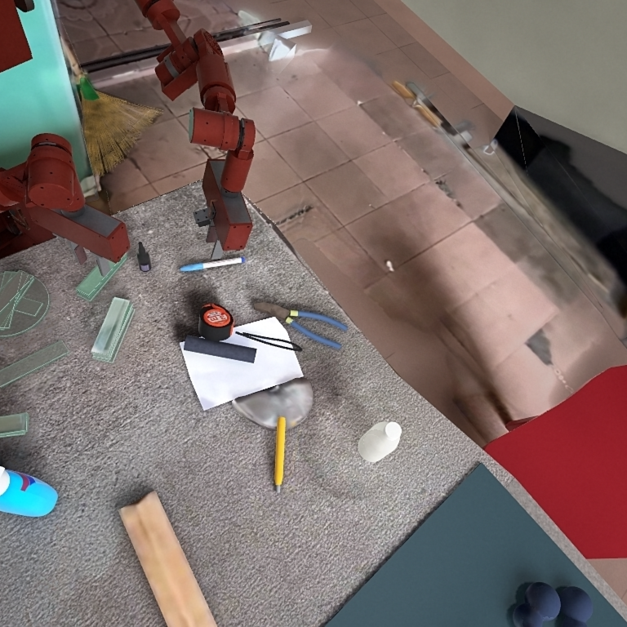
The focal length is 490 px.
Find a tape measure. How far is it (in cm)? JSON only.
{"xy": [223, 323], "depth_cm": 96.1}
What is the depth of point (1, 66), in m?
0.876
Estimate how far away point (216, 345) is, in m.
0.966
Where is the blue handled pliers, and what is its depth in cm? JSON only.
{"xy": [269, 309], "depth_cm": 105.7}
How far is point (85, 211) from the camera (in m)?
0.822
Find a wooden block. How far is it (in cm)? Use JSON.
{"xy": [163, 559], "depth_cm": 78.9}
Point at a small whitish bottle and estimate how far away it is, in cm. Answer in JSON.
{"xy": [375, 451], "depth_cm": 89.8}
